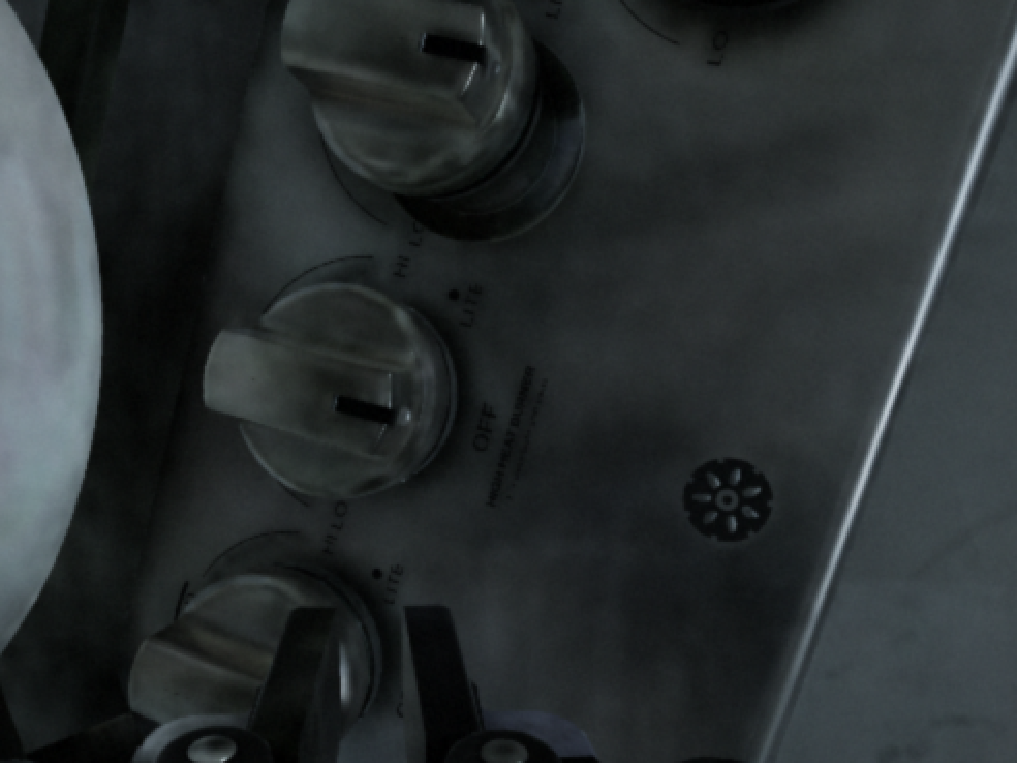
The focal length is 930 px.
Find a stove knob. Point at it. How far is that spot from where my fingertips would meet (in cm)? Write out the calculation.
Where the fingertips would meet: pixel (372, 672), depth ~ 13.9 cm
Stove knob: pixel (302, 383), depth ~ 16.4 cm
Forward = object depth - fingertip depth = 16.4 - 13.9 = 2.5 cm
Right of the fingertips ~ -1.3 cm
Down from the fingertips ~ -4.5 cm
Distance = sqrt(forward**2 + right**2 + down**2) = sqrt(2.5**2 + (-1.3)**2 + (-4.5)**2) = 5.3 cm
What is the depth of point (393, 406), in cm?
16.2
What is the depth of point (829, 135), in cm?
17.1
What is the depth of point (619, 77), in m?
0.18
